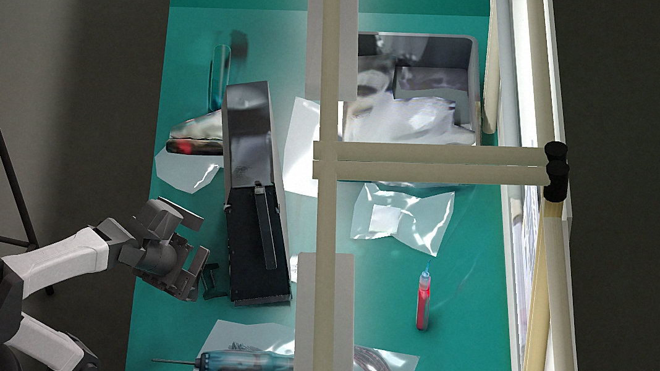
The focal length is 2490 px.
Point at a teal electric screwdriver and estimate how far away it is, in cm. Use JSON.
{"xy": [267, 365], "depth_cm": 446.3}
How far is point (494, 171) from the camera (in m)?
3.605
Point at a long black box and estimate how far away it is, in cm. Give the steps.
Pixel: (249, 207)
Opposite edges: (245, 82), (262, 303)
Apparent size = sqrt((262 - 245)**2 + (303 - 82)**2) = 222 px
Physical size ~ 41.9 cm
Distance = focal length * physical size / apparent size = 2490 * 41.9 / 222 = 470.0 cm
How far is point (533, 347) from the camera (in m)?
3.832
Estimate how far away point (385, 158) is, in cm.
363.6
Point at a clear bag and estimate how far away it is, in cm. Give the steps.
Pixel: (371, 207)
Opposite edges: (354, 204), (447, 224)
Apparent size = sqrt((447 - 354)**2 + (224 - 204)**2) = 95 px
Physical size ~ 19.3 cm
Distance = focal length * physical size / apparent size = 2490 * 19.3 / 95 = 505.9 cm
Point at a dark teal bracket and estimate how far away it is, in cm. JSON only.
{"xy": [209, 279], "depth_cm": 471.0}
